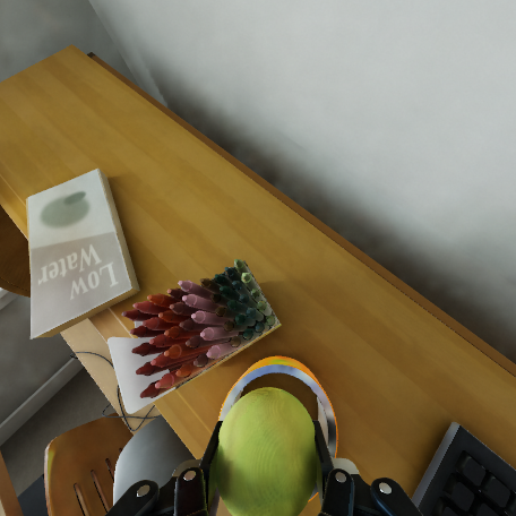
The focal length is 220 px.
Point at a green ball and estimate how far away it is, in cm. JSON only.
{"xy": [260, 429], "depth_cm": 11.7}
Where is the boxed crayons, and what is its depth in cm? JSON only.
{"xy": [263, 308], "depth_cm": 14.2}
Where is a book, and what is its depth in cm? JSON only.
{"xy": [63, 274], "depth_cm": 23.5}
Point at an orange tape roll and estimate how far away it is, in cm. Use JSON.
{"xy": [329, 431], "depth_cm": 16.0}
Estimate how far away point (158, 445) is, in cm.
24.3
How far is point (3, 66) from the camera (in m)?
0.433
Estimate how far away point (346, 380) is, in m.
0.215
